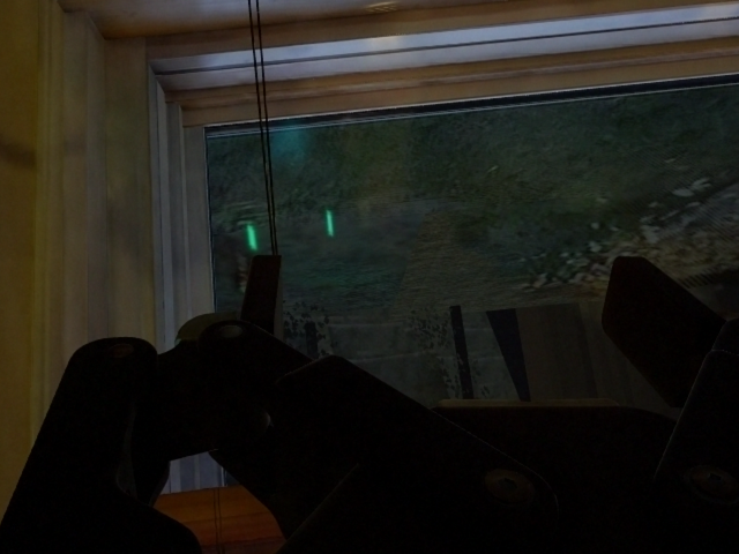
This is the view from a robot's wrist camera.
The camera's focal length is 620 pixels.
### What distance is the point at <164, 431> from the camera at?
roughly 0.107 m

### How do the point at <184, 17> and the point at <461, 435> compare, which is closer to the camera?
the point at <461, 435>

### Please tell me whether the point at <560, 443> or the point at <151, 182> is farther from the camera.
the point at <151, 182>

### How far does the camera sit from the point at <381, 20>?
roughly 0.461 m

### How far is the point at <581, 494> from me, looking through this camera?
roughly 0.082 m

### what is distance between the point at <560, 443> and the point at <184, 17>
roughly 0.436 m

